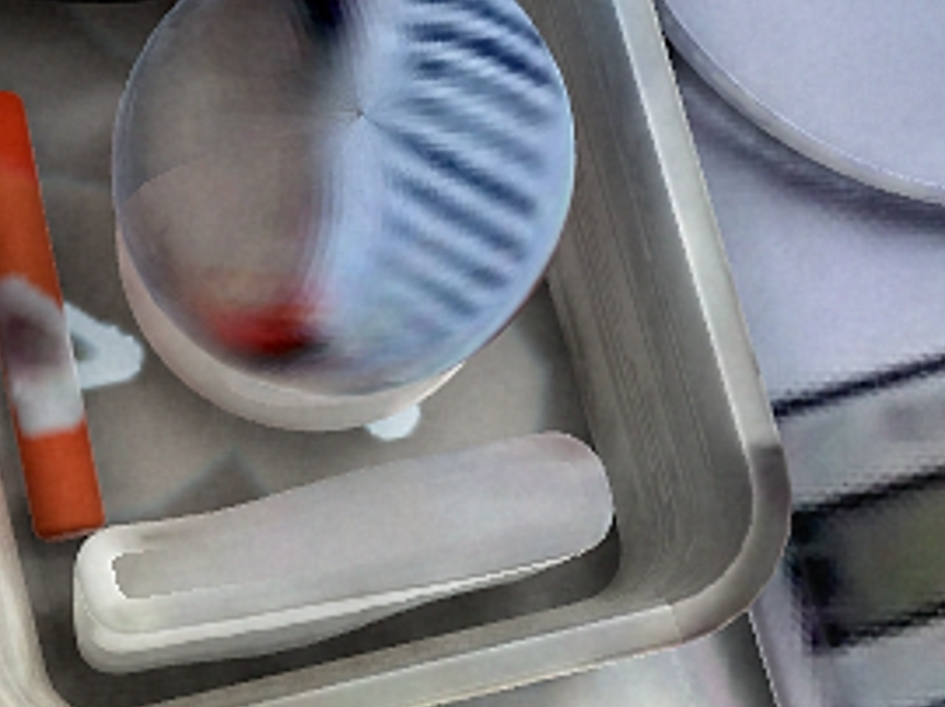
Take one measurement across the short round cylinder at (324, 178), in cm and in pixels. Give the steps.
True size ≈ 6.7 cm
Edge pixels: (112, 178), (574, 178)
Apparent size = 574 − 112 = 462 px
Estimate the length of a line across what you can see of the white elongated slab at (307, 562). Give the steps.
True size ≈ 8.0 cm
Edge pixels: (73, 617), (608, 493)
Apparent size = √((608 − 73)² + (617 − 493)²) = 549 px
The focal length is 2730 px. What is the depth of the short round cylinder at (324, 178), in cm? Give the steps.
Distance from the camera = focal length × true size / apparent size = 2730 × 6.7 / 462 = 39.6 cm
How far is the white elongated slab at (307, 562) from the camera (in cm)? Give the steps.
Distance from the camera = focal length × true size / apparent size = 2730 × 8.0 / 549 = 39.8 cm
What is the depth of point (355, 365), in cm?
39.7
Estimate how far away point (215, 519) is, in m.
0.40
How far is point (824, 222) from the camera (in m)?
0.44
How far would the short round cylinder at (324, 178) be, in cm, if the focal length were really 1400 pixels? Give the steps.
Distance from the camera = focal length × true size / apparent size = 1400 × 6.7 / 462 = 20.3 cm
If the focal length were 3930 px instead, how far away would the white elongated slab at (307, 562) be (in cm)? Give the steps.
Distance from the camera = focal length × true size / apparent size = 3930 × 8.0 / 549 = 57.3 cm
